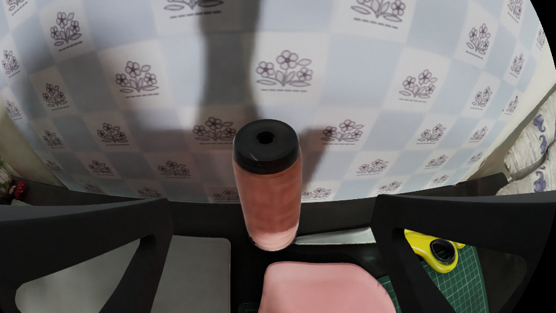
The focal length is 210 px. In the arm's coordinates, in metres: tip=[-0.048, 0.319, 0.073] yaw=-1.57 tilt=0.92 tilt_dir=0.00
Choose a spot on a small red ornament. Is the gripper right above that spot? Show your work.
Small red ornament: pixel (23, 185)
Where the gripper would land: (265, 264)
Offset right in the image ≈ -0.400 m
Offset up in the image ≈ 0.042 m
Image right, in the arm's axes = (cos(yaw), sin(yaw)) = (cos(-1.57), sin(-1.57)) = (0.001, -1.000)
Image up, in the arm's axes = (-sin(yaw), cos(yaw)) = (1.000, 0.001)
Move = offset right · image right + offset up · image up = -0.400 · (0.001, -1.000) + 0.042 · (1.000, 0.001) = (0.042, 0.400) m
New position = tip + move = (-0.048, 0.319) + (0.042, 0.400) = (-0.006, 0.719) m
Distance to move = √(0.042² + 0.400²) = 0.402 m
Lined up (within 0.02 m)? 0.402 ≥ 0.02, so no
